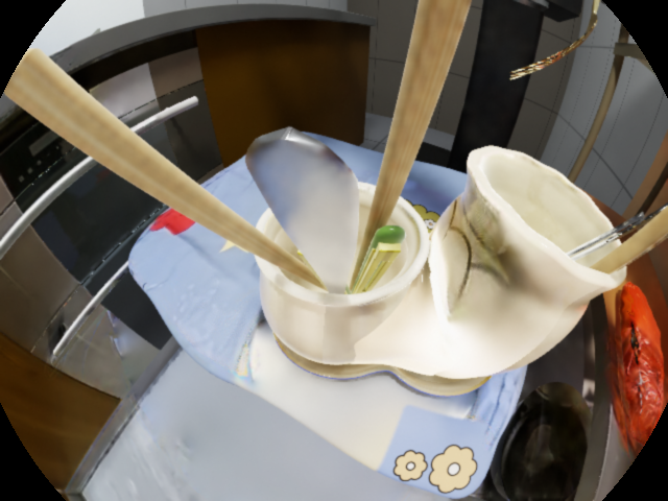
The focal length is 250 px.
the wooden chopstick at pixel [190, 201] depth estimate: 4.0 cm
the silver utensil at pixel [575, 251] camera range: 6.7 cm
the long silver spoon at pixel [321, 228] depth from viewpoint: 3.9 cm
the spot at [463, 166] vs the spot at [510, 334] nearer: the spot at [510, 334]
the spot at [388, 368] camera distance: 16.7 cm
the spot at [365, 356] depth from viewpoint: 11.8 cm
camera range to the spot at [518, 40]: 29.9 cm
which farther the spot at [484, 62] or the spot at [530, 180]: the spot at [484, 62]
